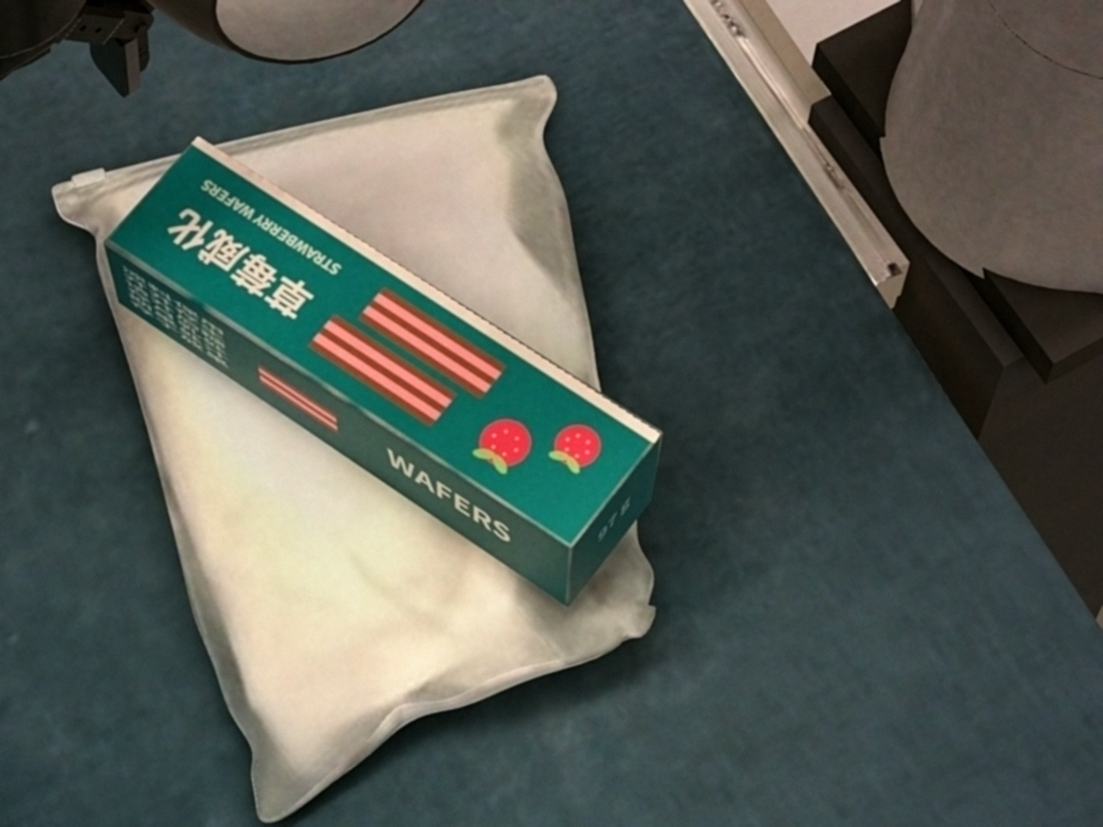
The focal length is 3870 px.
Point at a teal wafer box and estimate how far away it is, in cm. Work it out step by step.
Pixel: (534, 477)
Edges: (142, 198), (629, 529)
Apparent size = sqrt((629 - 142)**2 + (529 - 198)**2) = 589 px
Real size ~ 22.1 cm
Depth = focal length * real size / apparent size = 3870 * 22.1 / 589 = 145.2 cm
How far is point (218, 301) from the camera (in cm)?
142.7
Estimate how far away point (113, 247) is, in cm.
143.7
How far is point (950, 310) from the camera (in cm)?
156.4
